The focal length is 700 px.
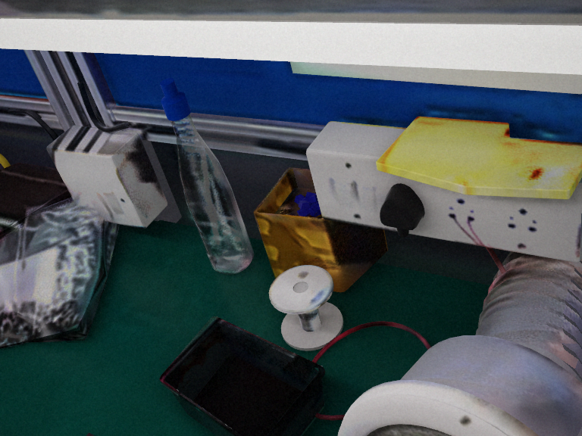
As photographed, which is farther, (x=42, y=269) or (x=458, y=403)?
(x=42, y=269)

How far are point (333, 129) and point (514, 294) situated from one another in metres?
0.23

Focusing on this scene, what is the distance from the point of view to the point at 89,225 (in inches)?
36.74

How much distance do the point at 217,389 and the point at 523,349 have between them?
0.34 m

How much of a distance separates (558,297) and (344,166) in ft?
0.72

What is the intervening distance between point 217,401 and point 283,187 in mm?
250

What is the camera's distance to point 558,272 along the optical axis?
61.0 centimetres

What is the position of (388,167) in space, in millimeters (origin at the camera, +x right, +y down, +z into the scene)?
(84, -44, 605)

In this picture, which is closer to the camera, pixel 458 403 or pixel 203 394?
pixel 458 403

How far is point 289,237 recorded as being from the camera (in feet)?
2.51

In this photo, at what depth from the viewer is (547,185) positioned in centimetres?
53.7

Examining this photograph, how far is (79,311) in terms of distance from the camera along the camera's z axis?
83.7 centimetres

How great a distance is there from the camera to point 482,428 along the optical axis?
41.9cm

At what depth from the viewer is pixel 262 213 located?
75.8 cm

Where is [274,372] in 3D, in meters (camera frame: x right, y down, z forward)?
(-0.017, 0.157, 0.710)

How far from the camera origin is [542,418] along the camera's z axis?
441 millimetres

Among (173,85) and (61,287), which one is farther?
(61,287)

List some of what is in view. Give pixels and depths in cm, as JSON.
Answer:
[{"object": "empty white spool", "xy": [311, 299], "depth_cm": 70.9}, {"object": "clear bottle", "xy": [200, 182], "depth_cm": 77.1}, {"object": "black box", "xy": [236, 397], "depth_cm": 70.7}]
